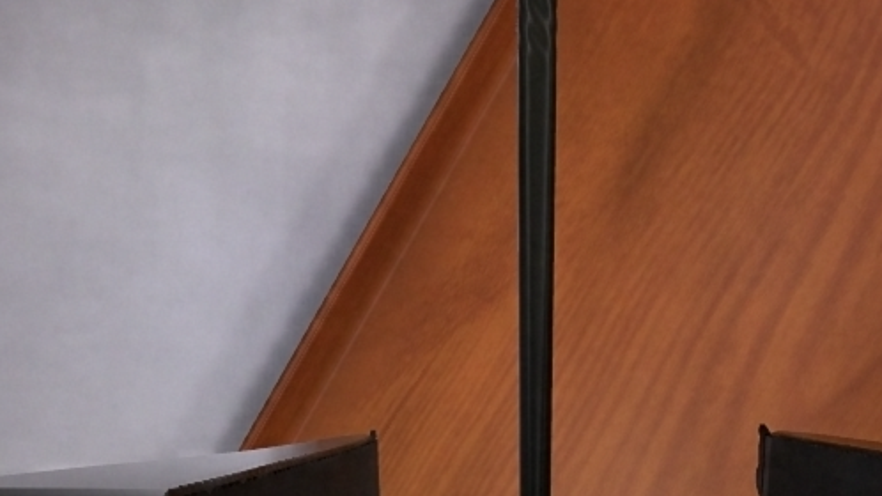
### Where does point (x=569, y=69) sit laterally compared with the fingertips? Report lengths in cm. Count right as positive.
0.9

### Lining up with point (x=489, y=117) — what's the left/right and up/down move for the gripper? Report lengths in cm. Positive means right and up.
-1.1, 5.0

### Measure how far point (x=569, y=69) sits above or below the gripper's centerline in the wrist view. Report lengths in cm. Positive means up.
6.2

